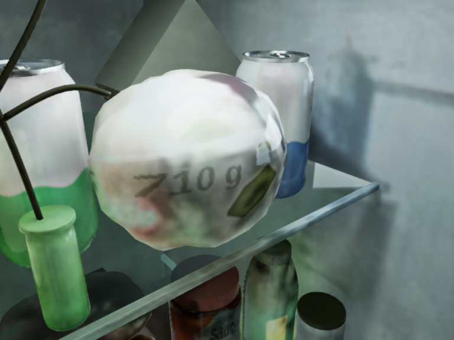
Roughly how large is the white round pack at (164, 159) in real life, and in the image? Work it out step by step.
True span ≈ 12.3 cm
Opposite edges: (88, 165), (287, 151)
Span in the image = √((287 − 88)² + (165 − 151)²) = 199 px
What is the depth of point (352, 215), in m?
0.404
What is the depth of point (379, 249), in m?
0.388
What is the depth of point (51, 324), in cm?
20.1
